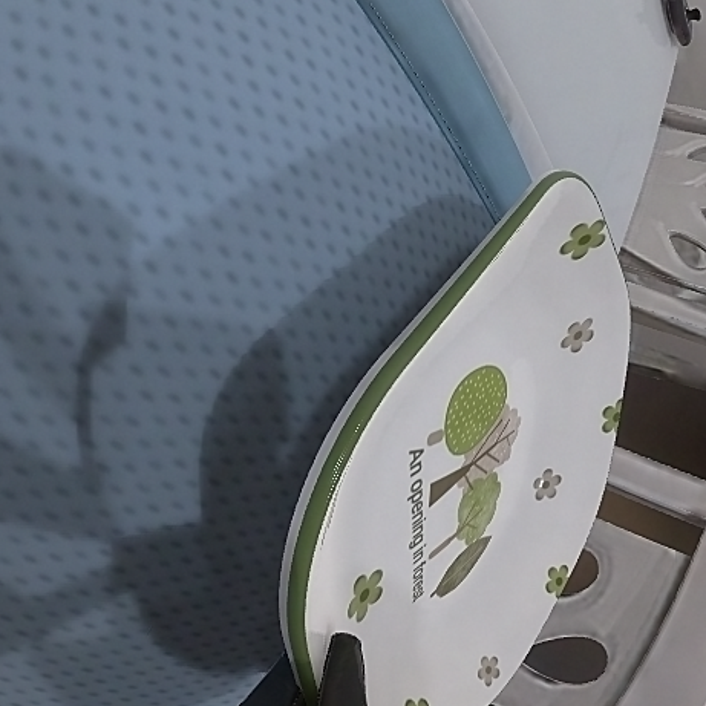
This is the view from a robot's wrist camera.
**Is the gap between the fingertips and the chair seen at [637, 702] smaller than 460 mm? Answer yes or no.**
yes

